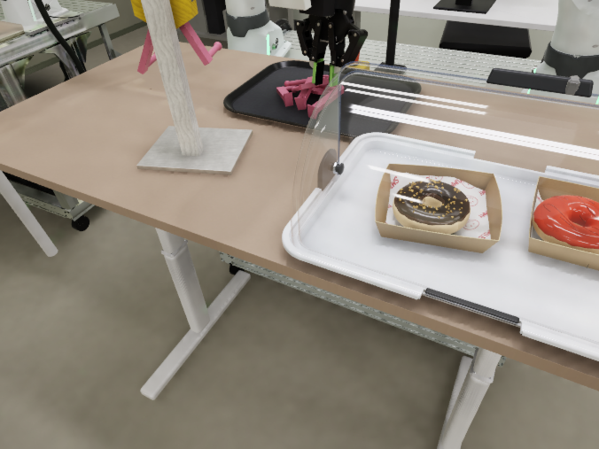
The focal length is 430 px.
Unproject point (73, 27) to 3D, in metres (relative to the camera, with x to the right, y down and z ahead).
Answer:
(-0.869, -0.755, 1.647)

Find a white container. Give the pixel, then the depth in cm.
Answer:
(533, 172), 37.4 cm

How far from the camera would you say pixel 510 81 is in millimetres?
426

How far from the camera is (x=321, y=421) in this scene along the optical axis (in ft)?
4.178

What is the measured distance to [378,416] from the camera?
1.275m

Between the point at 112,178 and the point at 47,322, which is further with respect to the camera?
the point at 47,322

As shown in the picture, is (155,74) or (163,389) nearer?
(155,74)

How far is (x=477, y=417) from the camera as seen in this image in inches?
49.54

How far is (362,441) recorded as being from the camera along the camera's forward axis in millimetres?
1225

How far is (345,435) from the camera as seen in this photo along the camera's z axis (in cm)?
124.0

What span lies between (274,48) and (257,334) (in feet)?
3.097

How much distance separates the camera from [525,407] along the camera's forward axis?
1.272m

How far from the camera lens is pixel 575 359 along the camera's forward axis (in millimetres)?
412

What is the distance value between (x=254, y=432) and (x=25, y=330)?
95.0 centimetres

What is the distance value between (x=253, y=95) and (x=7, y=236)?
1691mm

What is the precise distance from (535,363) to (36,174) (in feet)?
2.467

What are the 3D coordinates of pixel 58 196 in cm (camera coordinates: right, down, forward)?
(-102.1, -12.0, 181.7)

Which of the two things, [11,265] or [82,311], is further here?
[11,265]
